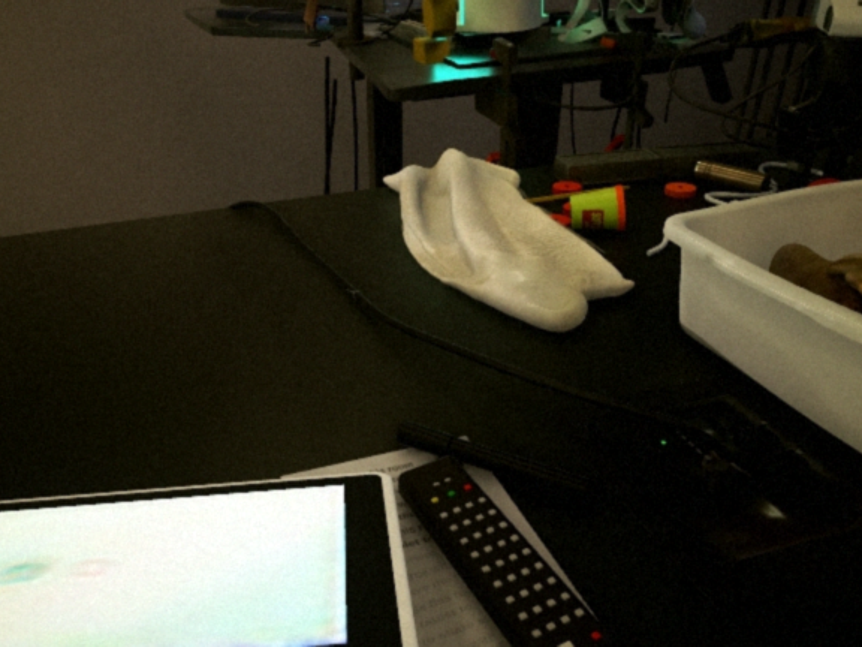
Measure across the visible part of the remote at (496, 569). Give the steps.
True size ≈ 4.3 cm
Opposite edges: (471, 592), (529, 542)
Apparent size = √((529 − 471)² + (592 − 542)²) = 77 px
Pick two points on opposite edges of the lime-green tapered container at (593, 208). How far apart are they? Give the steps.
True size ≈ 4.9 cm
Opposite edges: (570, 208), (618, 208)
Apparent size = 618 − 570 = 48 px
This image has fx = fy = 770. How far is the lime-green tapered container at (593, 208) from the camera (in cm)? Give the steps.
Depth = focal length × true size ÷ apparent size = 770 × 4.9 ÷ 48 = 78.6 cm
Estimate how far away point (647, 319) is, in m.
0.685
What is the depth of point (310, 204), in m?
0.983
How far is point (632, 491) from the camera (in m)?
0.491
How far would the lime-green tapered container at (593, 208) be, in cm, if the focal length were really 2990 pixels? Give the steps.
Depth = focal length × true size ÷ apparent size = 2990 × 4.9 ÷ 48 = 305.2 cm
